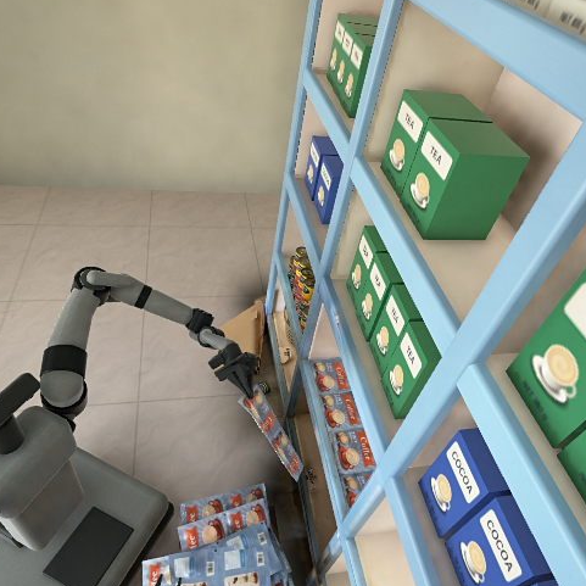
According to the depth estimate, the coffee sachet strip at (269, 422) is 114.5 cm from the camera.
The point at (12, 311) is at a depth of 211.0 cm.
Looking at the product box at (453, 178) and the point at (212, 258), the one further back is the point at (212, 258).
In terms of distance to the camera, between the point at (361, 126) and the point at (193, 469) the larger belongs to the point at (193, 469).
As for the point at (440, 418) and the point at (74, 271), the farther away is the point at (74, 271).
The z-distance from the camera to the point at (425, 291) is 70.5 cm.
